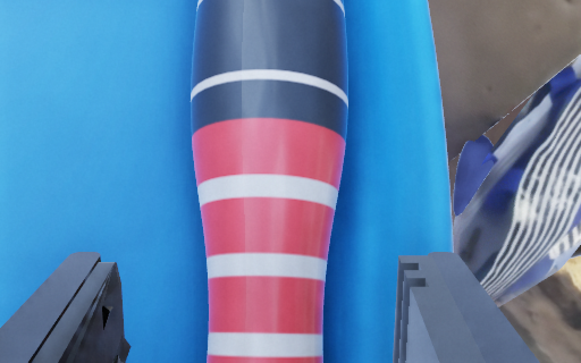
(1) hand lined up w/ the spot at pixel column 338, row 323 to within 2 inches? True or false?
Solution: True.
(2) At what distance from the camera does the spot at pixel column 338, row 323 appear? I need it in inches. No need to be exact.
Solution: 5 inches.
